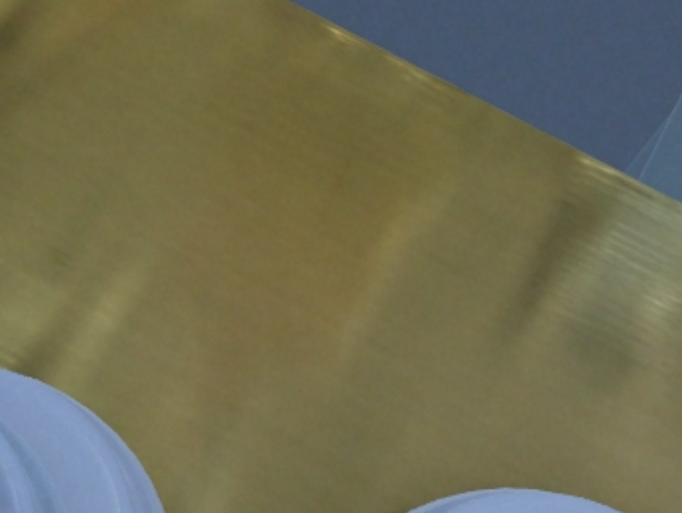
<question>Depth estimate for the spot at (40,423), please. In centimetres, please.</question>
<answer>23.8</answer>
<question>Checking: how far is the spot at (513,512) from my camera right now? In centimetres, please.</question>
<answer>24.3</answer>
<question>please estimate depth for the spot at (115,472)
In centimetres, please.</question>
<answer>23.5</answer>
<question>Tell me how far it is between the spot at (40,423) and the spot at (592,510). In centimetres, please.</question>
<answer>10.0</answer>
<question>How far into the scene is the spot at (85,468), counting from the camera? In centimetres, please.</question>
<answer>23.5</answer>
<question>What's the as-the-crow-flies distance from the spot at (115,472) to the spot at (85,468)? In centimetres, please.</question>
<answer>0.5</answer>
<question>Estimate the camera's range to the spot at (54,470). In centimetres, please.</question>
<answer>23.4</answer>
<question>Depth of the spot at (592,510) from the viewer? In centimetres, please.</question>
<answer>24.5</answer>
